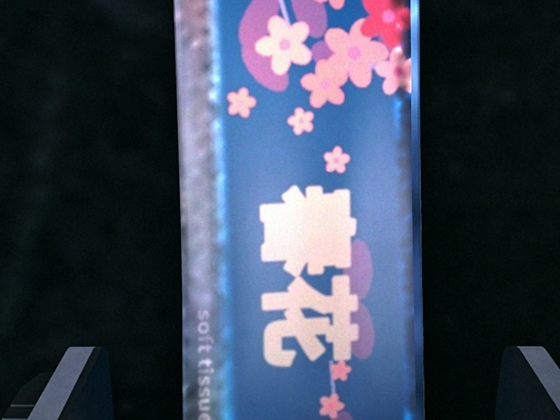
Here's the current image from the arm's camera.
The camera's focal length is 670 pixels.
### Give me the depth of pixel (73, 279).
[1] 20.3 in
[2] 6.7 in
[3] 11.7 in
[2]

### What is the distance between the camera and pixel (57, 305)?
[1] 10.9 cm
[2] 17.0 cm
[2]

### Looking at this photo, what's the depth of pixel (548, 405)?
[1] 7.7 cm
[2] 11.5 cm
[2]

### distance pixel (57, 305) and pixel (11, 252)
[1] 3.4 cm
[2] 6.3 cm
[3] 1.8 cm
[3]

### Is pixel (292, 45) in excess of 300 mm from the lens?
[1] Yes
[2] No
[2]

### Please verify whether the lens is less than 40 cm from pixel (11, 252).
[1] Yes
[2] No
[1]

